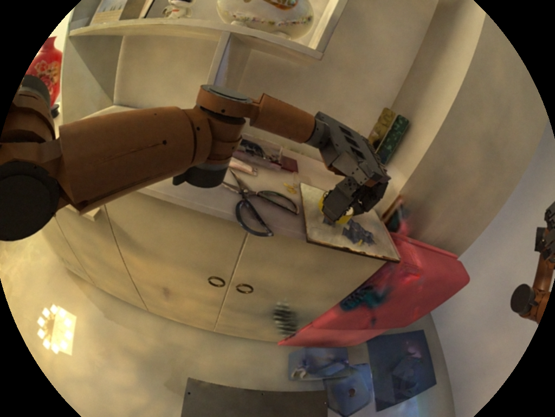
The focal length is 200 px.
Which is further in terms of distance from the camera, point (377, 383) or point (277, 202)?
point (377, 383)

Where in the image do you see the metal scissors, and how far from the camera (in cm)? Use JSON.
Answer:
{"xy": [240, 189], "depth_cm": 39.6}

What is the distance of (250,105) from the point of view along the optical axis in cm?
22.5

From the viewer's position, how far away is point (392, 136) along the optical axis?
490 mm

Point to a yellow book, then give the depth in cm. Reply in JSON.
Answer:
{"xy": [382, 126], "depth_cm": 48.7}

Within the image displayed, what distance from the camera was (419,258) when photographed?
0.50 m

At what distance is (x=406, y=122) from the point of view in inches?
17.84

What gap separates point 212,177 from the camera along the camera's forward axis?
0.27 metres

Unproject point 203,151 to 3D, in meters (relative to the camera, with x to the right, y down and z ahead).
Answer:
(-0.087, -0.066, 0.214)

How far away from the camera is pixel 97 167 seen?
104mm

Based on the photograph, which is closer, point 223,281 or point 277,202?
point 277,202

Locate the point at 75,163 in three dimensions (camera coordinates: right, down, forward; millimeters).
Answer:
(-147, -32, 86)

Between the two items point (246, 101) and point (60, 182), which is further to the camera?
point (246, 101)

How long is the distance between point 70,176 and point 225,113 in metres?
0.18

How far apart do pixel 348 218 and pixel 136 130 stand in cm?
39.6

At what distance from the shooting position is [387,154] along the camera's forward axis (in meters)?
0.52

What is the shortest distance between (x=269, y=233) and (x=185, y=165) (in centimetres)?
18.0

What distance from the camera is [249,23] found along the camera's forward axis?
264 millimetres

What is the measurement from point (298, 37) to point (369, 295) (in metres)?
0.71
